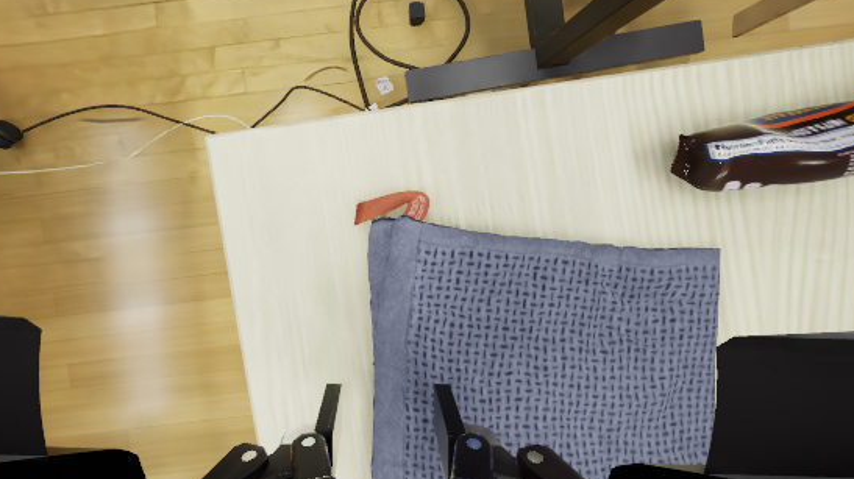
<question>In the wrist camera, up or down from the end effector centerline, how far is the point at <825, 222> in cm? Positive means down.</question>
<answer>-8.1</answer>
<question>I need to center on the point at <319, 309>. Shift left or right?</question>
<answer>left</answer>
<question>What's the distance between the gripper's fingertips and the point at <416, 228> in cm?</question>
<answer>8.1</answer>
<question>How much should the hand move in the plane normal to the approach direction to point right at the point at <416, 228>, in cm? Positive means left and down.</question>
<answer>-1.4, -7.8</answer>
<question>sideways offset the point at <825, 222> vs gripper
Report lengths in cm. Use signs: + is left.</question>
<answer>-22.0</answer>
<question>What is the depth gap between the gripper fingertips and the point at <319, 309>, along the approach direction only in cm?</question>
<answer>2.0</answer>
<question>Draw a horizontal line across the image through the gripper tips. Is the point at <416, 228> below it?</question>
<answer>no</answer>
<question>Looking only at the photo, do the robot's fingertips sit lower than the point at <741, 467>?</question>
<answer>no</answer>
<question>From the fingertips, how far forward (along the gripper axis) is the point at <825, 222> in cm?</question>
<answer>2.1</answer>
